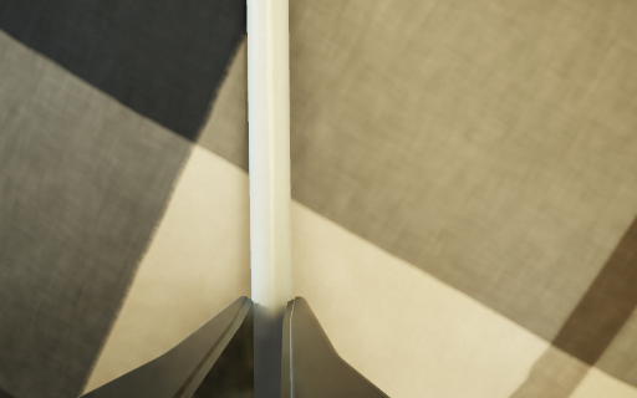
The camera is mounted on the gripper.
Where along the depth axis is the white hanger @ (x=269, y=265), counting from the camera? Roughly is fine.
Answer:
Approx. 0.11 m.
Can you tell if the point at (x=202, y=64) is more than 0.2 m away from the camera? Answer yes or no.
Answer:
No.
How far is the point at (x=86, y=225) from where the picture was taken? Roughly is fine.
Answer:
Approx. 0.13 m.
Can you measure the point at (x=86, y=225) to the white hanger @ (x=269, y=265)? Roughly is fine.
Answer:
Approx. 0.04 m.
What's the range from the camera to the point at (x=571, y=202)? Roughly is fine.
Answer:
Approx. 0.12 m.
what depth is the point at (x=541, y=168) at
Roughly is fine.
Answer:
Approx. 0.12 m.
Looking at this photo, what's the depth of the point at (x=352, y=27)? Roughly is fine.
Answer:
Approx. 0.11 m.
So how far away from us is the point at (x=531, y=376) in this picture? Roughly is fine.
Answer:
Approx. 0.13 m.
